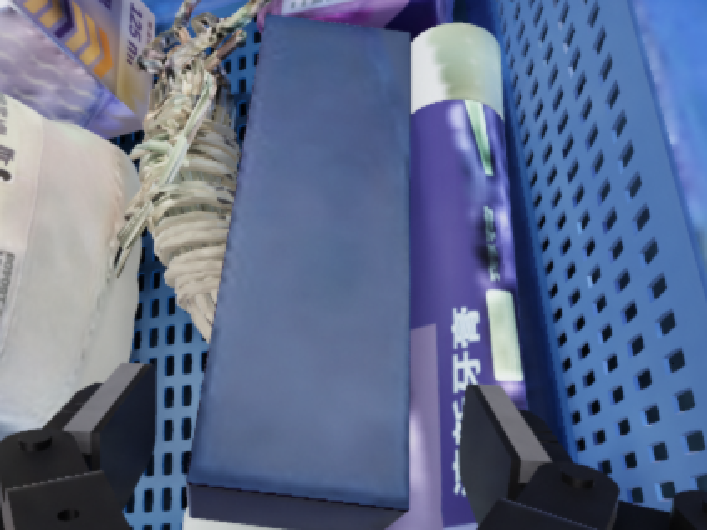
Comparing point [570, 377] with the dark blue box seen at [295, 296], the nearer to the camera is the dark blue box seen at [295, 296].
In the comparison between point [77, 191] and point [642, 298], the closer to the camera is point [642, 298].
Looking at point [620, 101] and point [76, 61], what sits nearer the lens is point [620, 101].
The depth of point [528, 350] is 0.225 m.
The camera is separated from point [438, 246] by 0.201 m.
